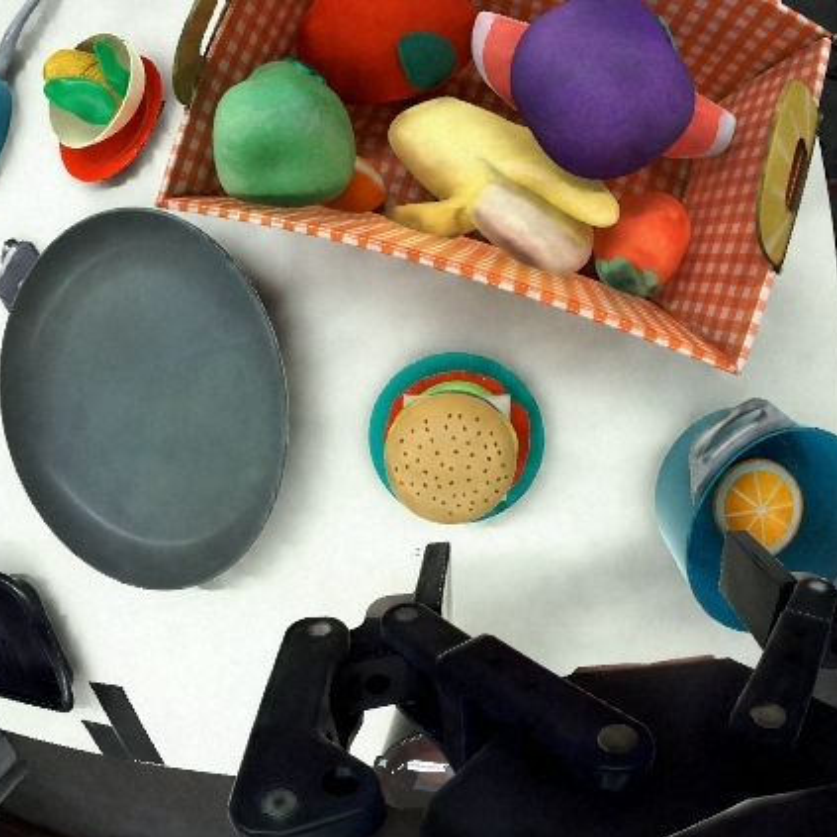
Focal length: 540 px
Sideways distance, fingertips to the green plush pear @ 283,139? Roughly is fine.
Roughly 11 centimeters left for the green plush pear @ 283,139.

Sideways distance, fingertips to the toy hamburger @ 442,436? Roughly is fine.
Roughly 5 centimeters left for the toy hamburger @ 442,436.

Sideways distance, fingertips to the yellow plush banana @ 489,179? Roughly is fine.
Roughly 3 centimeters left for the yellow plush banana @ 489,179.

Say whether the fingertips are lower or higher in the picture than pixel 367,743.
The fingertips are higher in the picture.

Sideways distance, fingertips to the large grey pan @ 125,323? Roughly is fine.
Roughly 27 centimeters left for the large grey pan @ 125,323.

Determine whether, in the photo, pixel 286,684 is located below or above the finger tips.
Pixel 286,684 appears below the finger tips in the photo.

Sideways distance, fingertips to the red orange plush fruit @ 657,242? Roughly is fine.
Roughly 4 centimeters right for the red orange plush fruit @ 657,242.

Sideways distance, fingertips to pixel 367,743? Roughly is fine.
Roughly 13 centimeters left for pixel 367,743.

